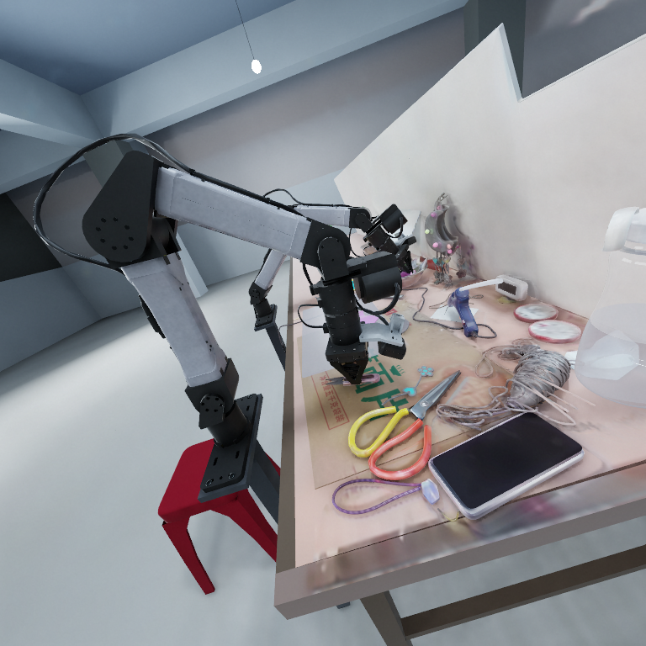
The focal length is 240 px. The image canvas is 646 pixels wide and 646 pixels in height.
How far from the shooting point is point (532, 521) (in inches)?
9.87

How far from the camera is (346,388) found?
0.503m

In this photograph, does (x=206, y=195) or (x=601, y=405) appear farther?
(x=601, y=405)

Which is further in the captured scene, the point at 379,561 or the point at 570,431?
the point at 570,431

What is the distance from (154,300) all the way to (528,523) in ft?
1.660

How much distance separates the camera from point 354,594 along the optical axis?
0.261m

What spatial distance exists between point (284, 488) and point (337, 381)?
0.195 meters

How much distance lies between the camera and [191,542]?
2.776ft

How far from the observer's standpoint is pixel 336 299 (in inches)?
14.52

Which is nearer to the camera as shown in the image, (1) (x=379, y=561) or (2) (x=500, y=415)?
(1) (x=379, y=561)

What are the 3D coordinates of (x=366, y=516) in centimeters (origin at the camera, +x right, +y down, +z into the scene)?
(5.3, 23.6, 29.8)

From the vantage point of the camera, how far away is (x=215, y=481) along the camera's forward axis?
1.264 ft

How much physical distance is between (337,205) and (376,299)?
511mm

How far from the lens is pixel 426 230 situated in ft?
2.336

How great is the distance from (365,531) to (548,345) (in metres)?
0.449

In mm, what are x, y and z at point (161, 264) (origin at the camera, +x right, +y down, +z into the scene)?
(-206, -74, 311)

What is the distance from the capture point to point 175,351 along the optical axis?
365mm

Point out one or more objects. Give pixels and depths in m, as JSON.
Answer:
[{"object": "white digital clock", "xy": [514, 293], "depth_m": 0.583}, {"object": "round tin", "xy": [536, 330], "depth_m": 0.476}, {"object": "black phone", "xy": [515, 472], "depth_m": 0.283}, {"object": "scissors", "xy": [420, 405], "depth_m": 0.398}]
